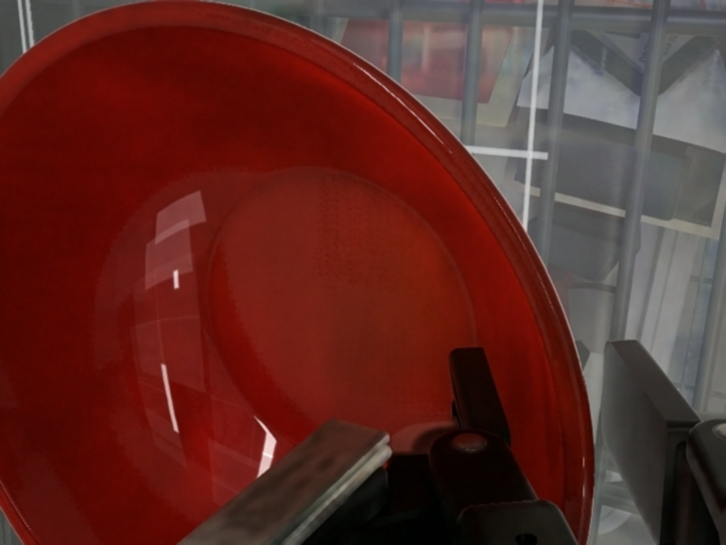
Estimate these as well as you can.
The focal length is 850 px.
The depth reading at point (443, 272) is 20 cm.
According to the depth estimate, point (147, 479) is 23 cm from the camera.
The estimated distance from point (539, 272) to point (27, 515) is 15 cm.
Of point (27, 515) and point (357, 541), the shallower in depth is point (357, 541).
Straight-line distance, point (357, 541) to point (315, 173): 11 cm.
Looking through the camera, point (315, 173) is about 21 cm away.
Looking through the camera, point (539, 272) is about 13 cm away.
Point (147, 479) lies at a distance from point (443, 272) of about 10 cm.
